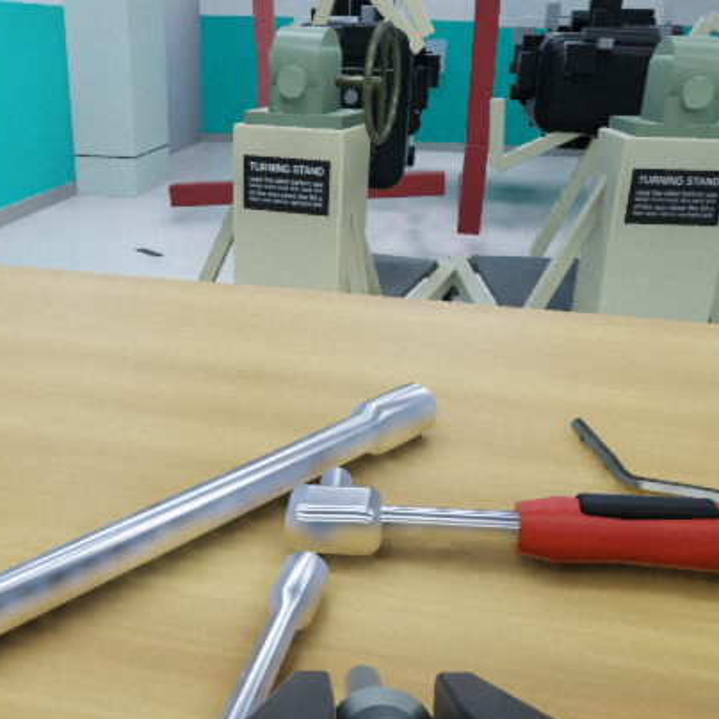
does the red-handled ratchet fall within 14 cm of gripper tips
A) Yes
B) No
B)
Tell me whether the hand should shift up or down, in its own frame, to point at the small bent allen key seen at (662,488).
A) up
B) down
B)
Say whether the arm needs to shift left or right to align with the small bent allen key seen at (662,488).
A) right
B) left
A)
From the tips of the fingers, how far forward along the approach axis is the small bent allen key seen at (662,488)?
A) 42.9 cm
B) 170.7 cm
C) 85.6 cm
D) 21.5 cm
D)
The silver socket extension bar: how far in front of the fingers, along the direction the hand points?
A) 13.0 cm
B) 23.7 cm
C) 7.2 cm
A)
